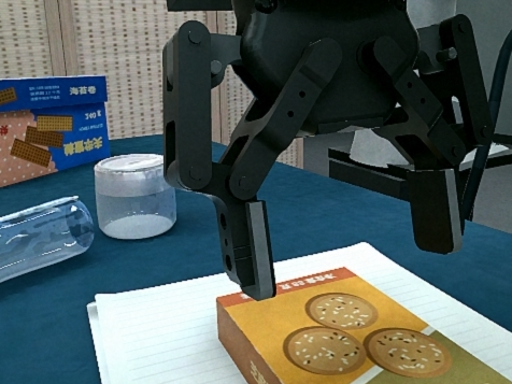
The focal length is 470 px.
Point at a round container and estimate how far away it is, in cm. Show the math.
Position in the image: (156, 201)
Edges: (96, 207), (176, 206)
Span in pixels = sqrt((176 - 96)**2 + (207 - 206)**2) = 80 px
True span ~ 7.2 cm
Depth = focal length * true span / span in pixels = 470 * 7.2 / 80 = 42.3 cm
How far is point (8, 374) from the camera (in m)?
0.248
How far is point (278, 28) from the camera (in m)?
0.178
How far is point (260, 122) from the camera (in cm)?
17.6
